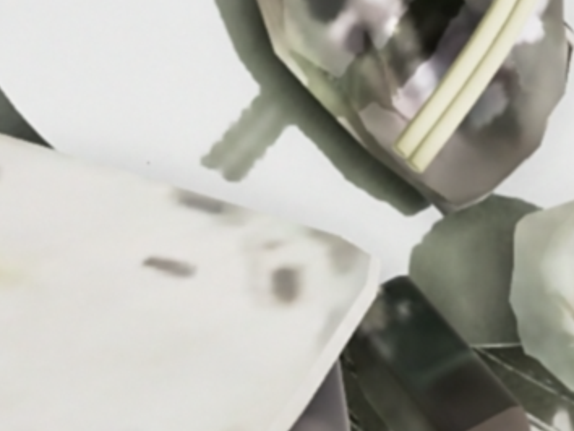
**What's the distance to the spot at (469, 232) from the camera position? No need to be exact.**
Roughly 31 centimetres.

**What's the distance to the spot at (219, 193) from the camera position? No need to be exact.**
Roughly 31 centimetres.

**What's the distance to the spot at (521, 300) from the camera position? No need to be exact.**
Roughly 29 centimetres.

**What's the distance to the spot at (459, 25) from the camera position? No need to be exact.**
Roughly 30 centimetres.

